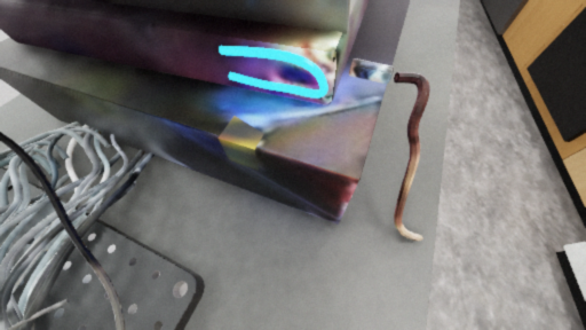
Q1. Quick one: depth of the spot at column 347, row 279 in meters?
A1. 0.178 m

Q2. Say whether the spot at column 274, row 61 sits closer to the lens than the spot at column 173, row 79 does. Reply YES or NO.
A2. YES

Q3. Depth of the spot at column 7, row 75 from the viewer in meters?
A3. 0.216 m

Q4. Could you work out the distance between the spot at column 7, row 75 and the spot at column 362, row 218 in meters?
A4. 0.385 m

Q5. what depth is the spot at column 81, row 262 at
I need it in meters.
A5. 0.180 m

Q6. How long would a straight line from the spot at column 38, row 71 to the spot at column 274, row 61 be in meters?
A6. 0.235 m

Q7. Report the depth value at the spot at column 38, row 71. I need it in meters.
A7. 0.197 m

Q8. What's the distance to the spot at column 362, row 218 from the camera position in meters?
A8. 0.204 m

